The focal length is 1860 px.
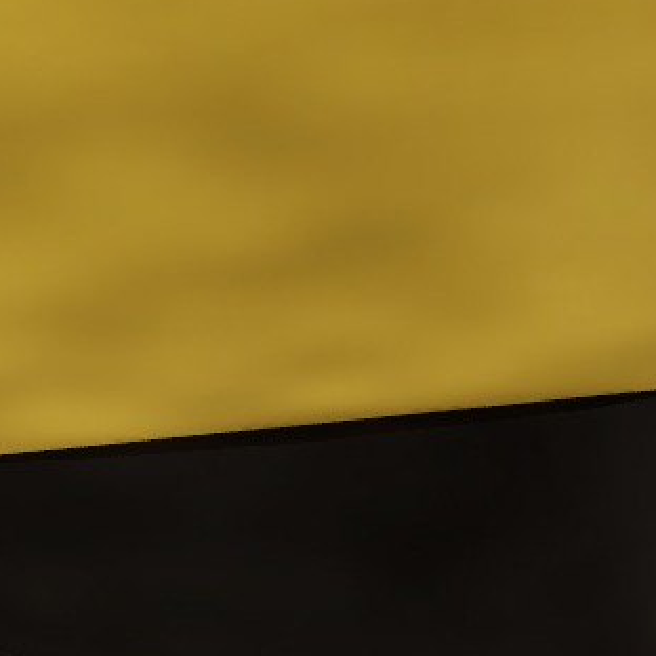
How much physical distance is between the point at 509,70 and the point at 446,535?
0.022 metres

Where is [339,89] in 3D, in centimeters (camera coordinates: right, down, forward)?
(0.0, -0.4, 3.4)

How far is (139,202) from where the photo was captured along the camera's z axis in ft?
0.122

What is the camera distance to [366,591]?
55mm

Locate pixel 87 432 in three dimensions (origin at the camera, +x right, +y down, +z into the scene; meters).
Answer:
(-0.006, 0.003, 0.049)

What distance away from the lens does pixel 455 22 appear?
0.107ft

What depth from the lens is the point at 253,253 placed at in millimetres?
40

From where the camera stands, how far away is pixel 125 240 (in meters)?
0.039

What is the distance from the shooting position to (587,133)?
0.121 ft

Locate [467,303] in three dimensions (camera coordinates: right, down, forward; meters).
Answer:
(0.003, -0.001, 0.044)

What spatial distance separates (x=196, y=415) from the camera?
0.160 feet

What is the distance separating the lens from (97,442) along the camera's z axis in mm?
50

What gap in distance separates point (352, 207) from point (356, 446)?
0.013 meters

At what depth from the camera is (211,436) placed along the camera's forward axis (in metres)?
0.050
